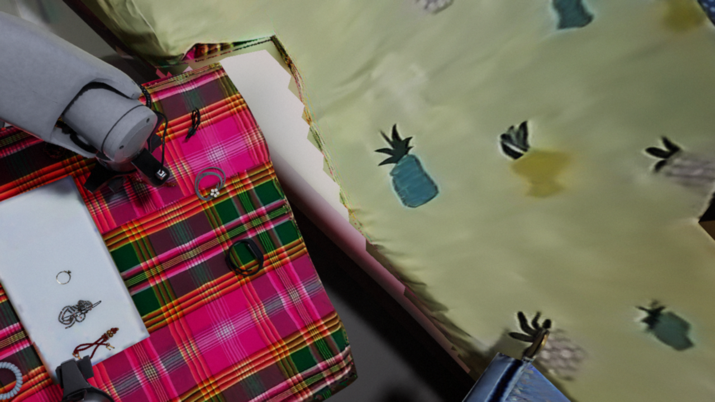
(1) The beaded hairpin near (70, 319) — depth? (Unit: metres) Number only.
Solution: 0.947
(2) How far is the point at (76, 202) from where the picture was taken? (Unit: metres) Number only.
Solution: 0.965
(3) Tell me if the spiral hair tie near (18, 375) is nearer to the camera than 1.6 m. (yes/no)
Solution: yes
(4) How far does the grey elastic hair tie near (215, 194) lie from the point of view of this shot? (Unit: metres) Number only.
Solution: 1.066
